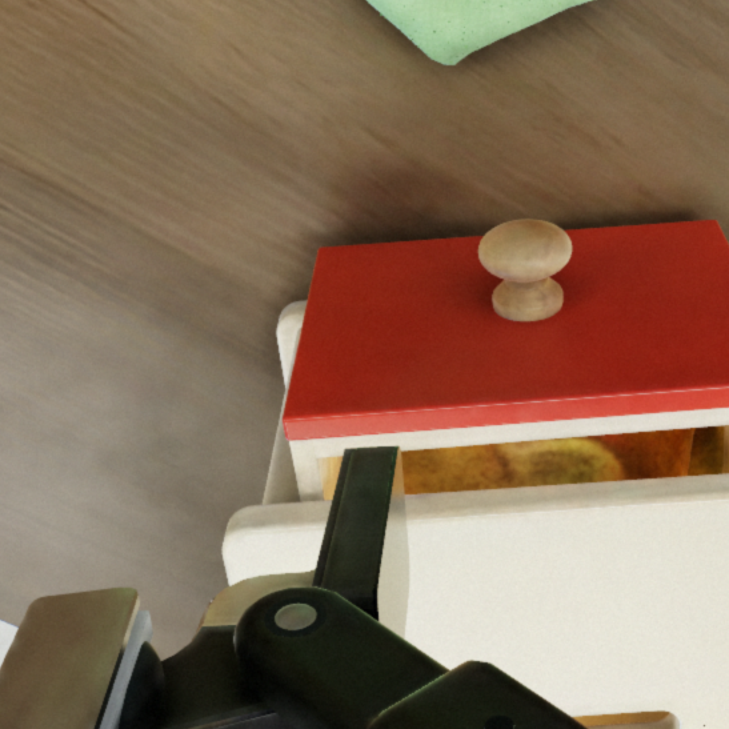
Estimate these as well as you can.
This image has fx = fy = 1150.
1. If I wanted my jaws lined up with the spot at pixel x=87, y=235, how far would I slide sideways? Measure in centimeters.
14.6 centimeters left
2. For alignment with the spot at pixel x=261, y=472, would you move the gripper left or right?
left
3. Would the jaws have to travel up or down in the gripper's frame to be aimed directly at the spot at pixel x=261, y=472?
down
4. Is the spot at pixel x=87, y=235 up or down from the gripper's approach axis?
down
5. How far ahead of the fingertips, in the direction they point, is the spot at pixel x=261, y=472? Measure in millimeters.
187 millimeters
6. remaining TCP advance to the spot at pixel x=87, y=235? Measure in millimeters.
172 millimeters
